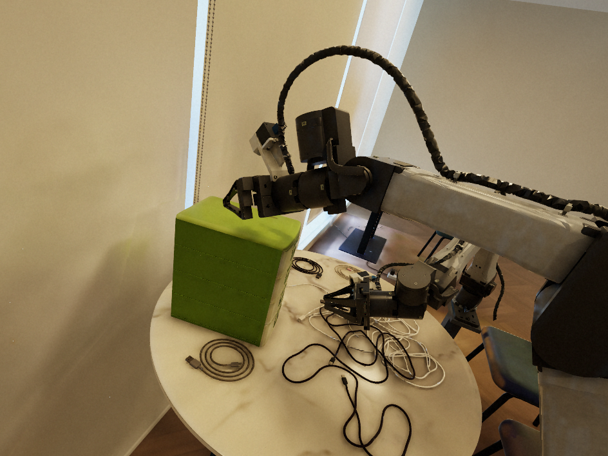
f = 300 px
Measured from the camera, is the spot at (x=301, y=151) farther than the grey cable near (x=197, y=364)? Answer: No.
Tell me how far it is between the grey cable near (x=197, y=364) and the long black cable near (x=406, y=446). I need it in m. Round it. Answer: 0.41 m.
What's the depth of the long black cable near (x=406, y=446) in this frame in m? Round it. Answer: 0.50 m.
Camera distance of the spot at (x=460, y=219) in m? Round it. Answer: 0.32 m.
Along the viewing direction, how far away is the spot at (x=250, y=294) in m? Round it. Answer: 0.59 m.
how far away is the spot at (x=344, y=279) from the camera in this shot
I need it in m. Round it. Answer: 1.01 m.
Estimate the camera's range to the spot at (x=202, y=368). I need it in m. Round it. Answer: 0.54 m.
